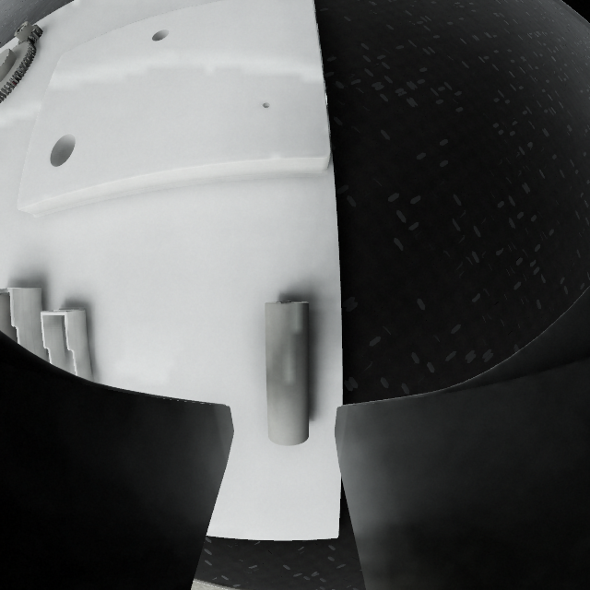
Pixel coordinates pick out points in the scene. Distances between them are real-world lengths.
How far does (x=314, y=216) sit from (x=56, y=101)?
150mm

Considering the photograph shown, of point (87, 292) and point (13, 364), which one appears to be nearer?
point (13, 364)

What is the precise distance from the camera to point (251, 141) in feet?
0.304

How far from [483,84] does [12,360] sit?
8.10 inches

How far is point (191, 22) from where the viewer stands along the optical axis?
9.2cm

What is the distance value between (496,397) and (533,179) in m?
0.163

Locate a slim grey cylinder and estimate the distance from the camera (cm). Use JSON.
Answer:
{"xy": [288, 417], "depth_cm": 9.2}

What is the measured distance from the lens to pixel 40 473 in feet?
0.049

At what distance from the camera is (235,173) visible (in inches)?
4.05

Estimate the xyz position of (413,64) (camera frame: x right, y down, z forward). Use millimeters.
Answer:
(63, -121, 112)

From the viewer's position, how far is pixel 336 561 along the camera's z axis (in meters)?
0.116

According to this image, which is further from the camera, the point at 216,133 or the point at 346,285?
the point at 346,285

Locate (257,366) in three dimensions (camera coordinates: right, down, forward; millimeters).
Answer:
(-14, 27, 107)

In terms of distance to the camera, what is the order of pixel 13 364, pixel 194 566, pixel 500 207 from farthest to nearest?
1. pixel 500 207
2. pixel 194 566
3. pixel 13 364

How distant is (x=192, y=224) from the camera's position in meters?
0.107

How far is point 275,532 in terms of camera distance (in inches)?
4.26

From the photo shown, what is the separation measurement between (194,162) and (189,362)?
0.075 meters

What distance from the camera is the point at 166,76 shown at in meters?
0.092
